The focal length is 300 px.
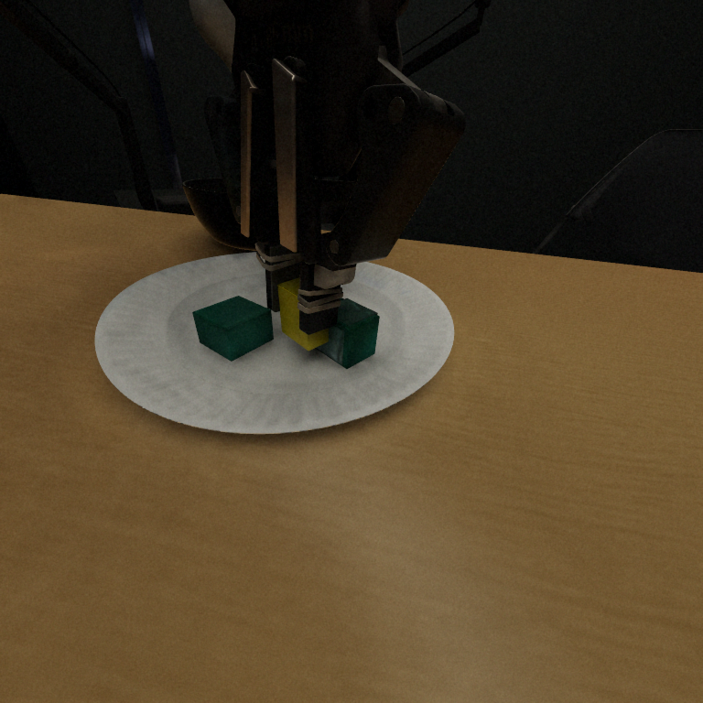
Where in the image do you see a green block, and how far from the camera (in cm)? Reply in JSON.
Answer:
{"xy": [246, 322], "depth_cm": 17.8}

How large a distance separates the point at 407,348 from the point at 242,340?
102 millimetres

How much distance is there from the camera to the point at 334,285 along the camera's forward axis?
0.14 meters

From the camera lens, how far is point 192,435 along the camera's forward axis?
0.452ft

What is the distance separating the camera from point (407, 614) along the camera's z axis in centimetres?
8.9

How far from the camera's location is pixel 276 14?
106 mm

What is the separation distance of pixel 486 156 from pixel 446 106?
6.529 ft

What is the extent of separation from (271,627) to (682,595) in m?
0.13

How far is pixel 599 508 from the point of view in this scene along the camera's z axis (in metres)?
0.12

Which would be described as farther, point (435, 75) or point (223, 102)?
point (435, 75)

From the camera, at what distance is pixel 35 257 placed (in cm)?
30.6

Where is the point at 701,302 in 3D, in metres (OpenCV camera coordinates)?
(0.378, -0.053, 0.326)

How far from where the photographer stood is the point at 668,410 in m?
0.17

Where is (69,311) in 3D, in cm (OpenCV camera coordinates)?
(-20.7, -2.9, 22.2)

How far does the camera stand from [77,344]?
18.9cm

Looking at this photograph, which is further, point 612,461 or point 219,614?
point 612,461

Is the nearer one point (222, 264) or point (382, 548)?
point (382, 548)

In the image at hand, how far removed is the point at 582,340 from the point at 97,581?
30.8 centimetres
